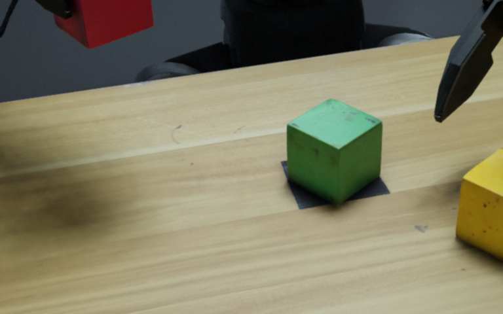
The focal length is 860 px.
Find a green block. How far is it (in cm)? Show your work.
Position in the image: (342, 159)
Edges: (334, 99), (334, 203)
Span in the image = 203 - 99 = 104 px
Real span ≈ 6.3 cm
Distance = focal length * real span / span in the image = 860 * 6.3 / 104 = 52.1 cm
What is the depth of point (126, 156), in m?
0.54
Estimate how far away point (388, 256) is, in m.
0.45
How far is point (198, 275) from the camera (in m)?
0.45
